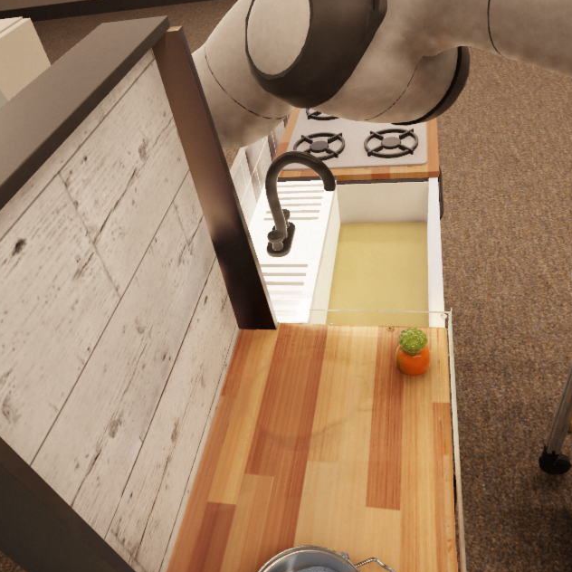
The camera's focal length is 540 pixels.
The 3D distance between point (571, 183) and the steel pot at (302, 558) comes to 1.575 meters.
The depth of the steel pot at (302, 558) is 0.434 meters.
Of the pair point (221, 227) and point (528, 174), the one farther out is point (528, 174).
